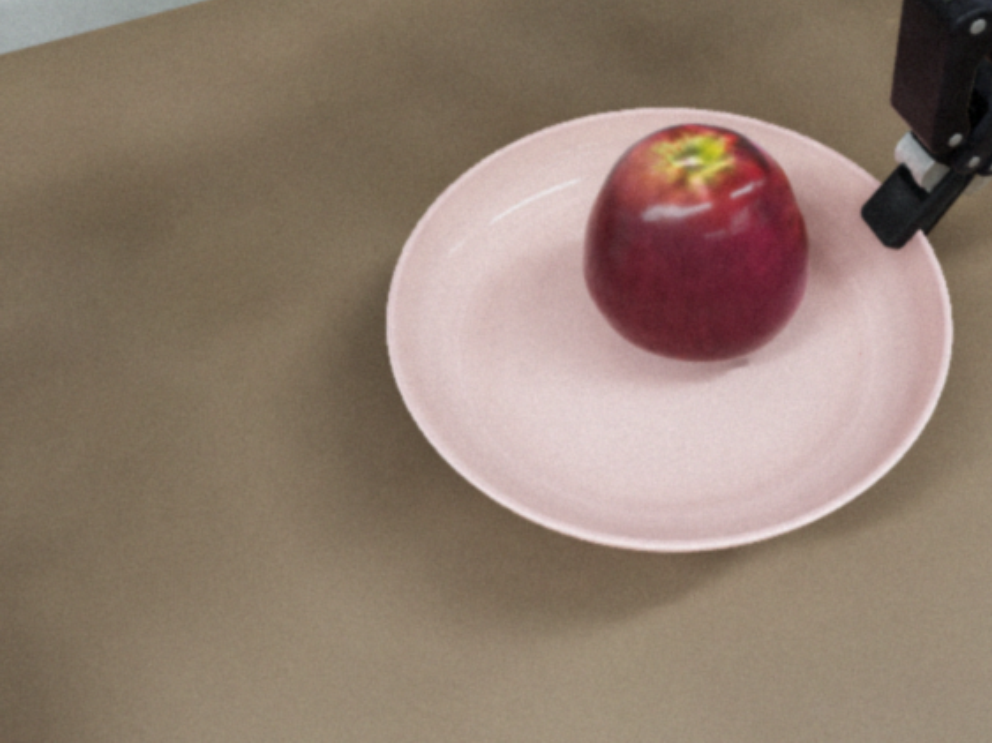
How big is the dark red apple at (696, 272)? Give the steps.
Physical size ≈ 8.1 cm
Opposite edges: (696, 123), (696, 363)
Size in pixels = 363 - 123 = 240 px
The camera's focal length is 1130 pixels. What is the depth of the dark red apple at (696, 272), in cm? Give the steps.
Depth = focal length × physical size / size in pixels = 1130 × 8.1 / 240 = 38.1 cm
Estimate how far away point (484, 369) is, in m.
0.412
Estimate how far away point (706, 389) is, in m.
0.402
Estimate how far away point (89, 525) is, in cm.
42.3
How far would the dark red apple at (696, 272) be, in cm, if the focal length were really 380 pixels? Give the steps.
Depth = focal length × physical size / size in pixels = 380 × 8.1 / 240 = 12.8 cm
